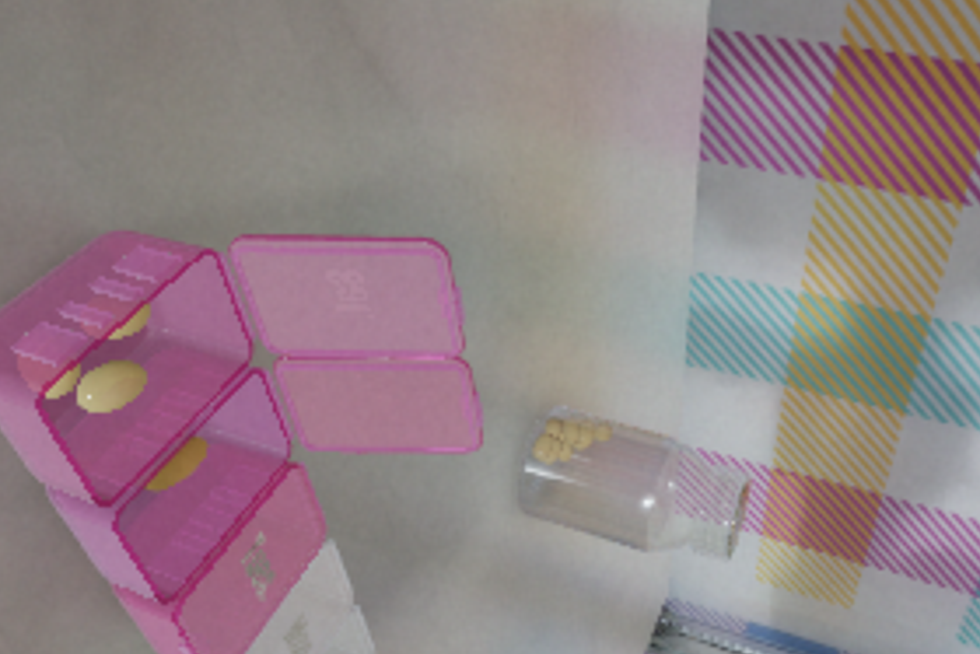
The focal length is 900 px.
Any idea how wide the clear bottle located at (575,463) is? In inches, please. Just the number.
2.0
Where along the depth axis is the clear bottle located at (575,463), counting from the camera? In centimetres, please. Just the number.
37.6
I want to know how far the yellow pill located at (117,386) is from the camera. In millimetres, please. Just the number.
155
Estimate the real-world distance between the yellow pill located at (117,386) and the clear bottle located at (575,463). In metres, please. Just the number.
0.239
